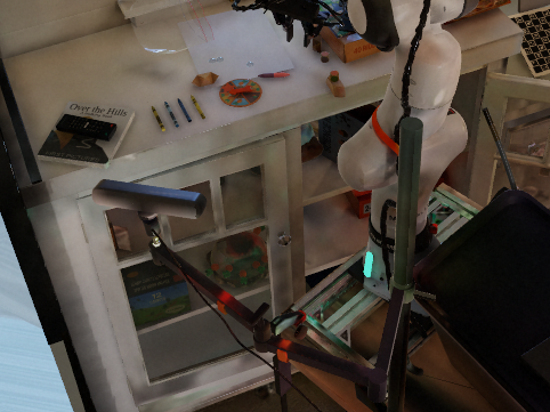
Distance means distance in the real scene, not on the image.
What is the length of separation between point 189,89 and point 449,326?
33.02 inches

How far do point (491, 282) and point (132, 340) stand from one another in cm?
109.0

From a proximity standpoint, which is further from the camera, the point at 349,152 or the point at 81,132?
the point at 81,132

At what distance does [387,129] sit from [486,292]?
0.355m

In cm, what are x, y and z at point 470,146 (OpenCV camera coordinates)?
(52.4, -15.9, 247.5)

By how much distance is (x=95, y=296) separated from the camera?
2265 millimetres

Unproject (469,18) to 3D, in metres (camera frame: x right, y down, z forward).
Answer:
(0.470, -0.453, 2.225)

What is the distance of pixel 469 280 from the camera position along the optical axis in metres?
1.699

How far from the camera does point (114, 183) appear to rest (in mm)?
1386

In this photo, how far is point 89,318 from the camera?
231.5 cm

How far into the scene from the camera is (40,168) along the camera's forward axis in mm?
1935

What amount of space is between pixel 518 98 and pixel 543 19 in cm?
32.9

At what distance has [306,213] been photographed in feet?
8.958

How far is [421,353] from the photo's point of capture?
1.851m

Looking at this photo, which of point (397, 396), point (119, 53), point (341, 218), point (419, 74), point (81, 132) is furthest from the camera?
point (341, 218)

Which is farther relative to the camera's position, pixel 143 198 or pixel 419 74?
pixel 419 74

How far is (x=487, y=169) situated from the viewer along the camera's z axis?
2.451 m
